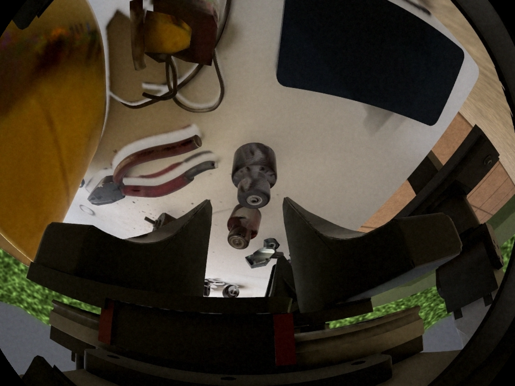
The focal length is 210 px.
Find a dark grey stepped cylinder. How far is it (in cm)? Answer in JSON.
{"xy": [256, 159], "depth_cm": 15.3}
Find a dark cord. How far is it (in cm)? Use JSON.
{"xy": [169, 95], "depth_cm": 12.9}
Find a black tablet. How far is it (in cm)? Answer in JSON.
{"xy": [349, 67], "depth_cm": 11.2}
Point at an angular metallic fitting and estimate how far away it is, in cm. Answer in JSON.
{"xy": [268, 251], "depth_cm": 28.3}
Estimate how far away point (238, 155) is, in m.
0.164
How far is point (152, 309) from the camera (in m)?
0.026
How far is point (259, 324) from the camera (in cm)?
2.5
